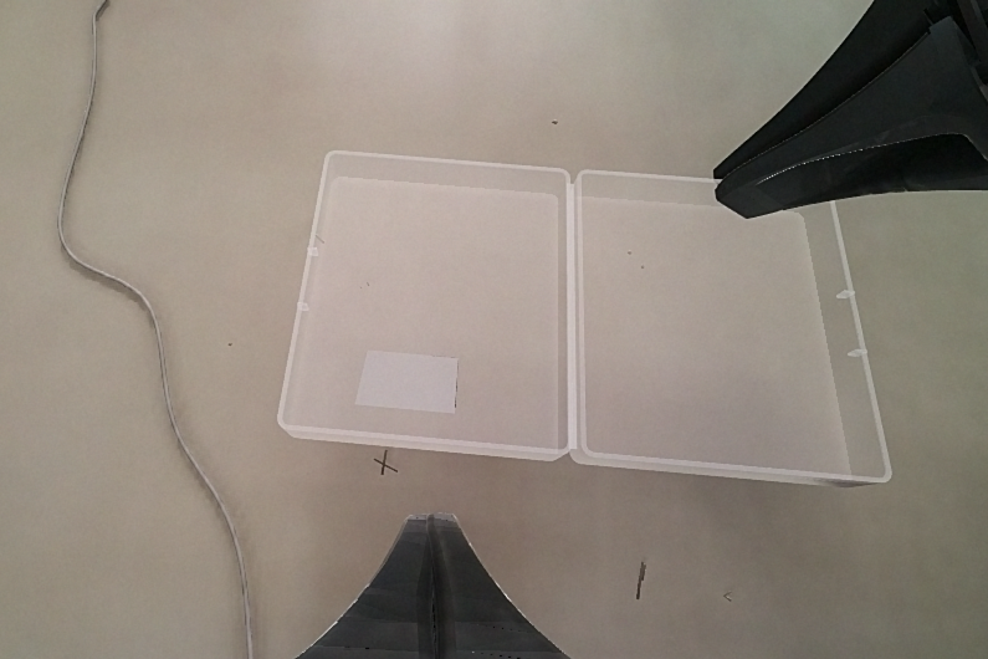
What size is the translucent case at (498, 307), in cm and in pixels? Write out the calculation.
True size ≈ 19.6 cm
Endpoints: (301, 290), (863, 340)
Apparent size = √((863 − 301)² + (340 − 290)²) = 564 px
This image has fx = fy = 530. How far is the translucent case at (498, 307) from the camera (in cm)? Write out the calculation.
Distance from the camera = focal length × true size ÷ apparent size = 530 × 19.6 ÷ 564 = 18.4 cm
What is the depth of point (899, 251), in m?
0.247
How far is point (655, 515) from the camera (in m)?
0.206
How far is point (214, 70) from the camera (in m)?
0.278
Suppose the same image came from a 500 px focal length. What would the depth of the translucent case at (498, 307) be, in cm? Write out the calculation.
Distance from the camera = focal length × true size ÷ apparent size = 500 × 19.6 ÷ 564 = 17.4 cm
